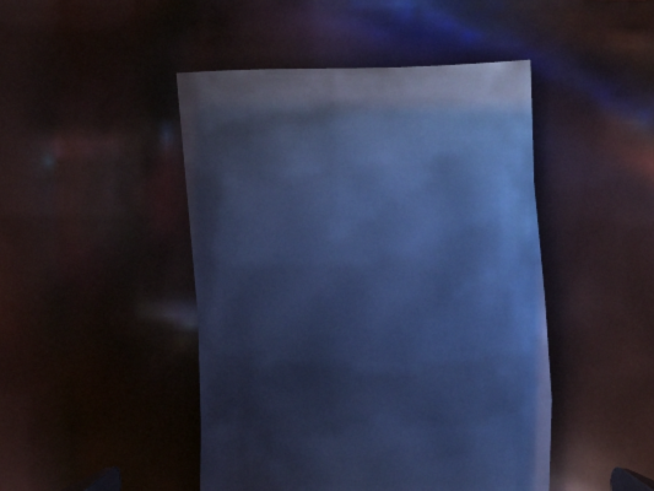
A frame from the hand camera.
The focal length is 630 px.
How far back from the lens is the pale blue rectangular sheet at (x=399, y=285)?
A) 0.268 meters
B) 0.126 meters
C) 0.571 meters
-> B) 0.126 meters
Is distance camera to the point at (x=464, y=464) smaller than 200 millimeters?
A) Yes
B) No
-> A) Yes
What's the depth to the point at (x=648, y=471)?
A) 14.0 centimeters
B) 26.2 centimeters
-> A) 14.0 centimeters
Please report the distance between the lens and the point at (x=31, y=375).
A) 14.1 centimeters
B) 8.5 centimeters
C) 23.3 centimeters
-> A) 14.1 centimeters
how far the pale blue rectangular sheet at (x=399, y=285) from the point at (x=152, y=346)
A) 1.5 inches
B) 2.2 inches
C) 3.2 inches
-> B) 2.2 inches
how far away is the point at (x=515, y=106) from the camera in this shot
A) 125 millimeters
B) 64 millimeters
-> A) 125 millimeters
